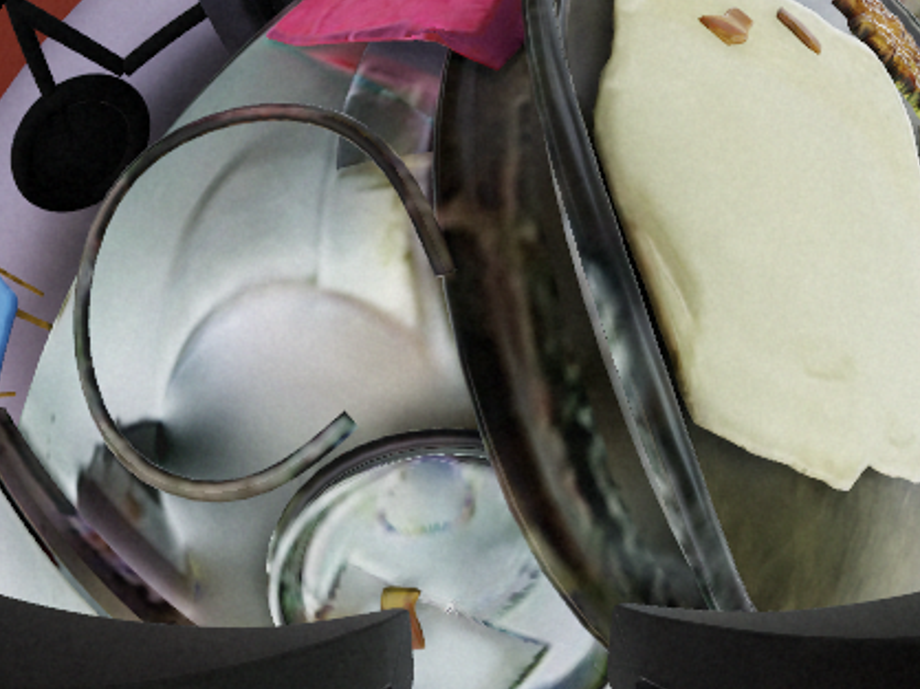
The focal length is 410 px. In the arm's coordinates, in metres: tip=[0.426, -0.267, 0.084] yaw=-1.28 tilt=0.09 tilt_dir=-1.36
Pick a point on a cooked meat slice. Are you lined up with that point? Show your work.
Cooked meat slice: pixel (738, 23)
Spot straight below the gripper: (477, 505)
Offset right in the image ~ 0.106 m
Offset up in the image ~ 0.198 m
Image right, in the arm's axes = (cos(yaw), sin(yaw)) = (cos(-1.28), sin(-1.28)) = (0.287, -0.958)
Image up, in the arm's axes = (-sin(yaw), cos(yaw)) = (0.958, 0.287)
Move = offset right * image right + offset up * image up = 0.106 * (0.287, -0.958) + 0.198 * (0.958, 0.287) = (0.220, -0.045) m
New position = tip + move = (0.426, -0.267) + (0.220, -0.045) = (0.646, -0.312) m
Distance to move = sqrt(0.220**2 + (-0.045)**2) = 0.225 m
Lined up (within 0.02 m)? 0.225 >= 0.02, so no
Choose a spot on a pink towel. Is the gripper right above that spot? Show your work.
Pink towel: pixel (467, 12)
Spot straight below the gripper: (477, 505)
Offset right in the image ~ -0.010 m
Offset up in the image ~ 0.188 m
Image right, in the arm's axes = (cos(yaw), sin(yaw)) = (cos(-1.28), sin(-1.28)) = (0.287, -0.958)
Image up, in the arm's axes = (-sin(yaw), cos(yaw)) = (0.958, 0.287)
Move = offset right * image right + offset up * image up = -0.010 * (0.287, -0.958) + 0.188 * (0.958, 0.287) = (0.177, 0.064) m
New position = tip + move = (0.426, -0.267) + (0.177, 0.064) = (0.603, -0.203) m
Distance to move = sqrt(0.177**2 + 0.064**2) = 0.188 m
Lined up (within 0.02 m)? 0.188 >= 0.02, so no
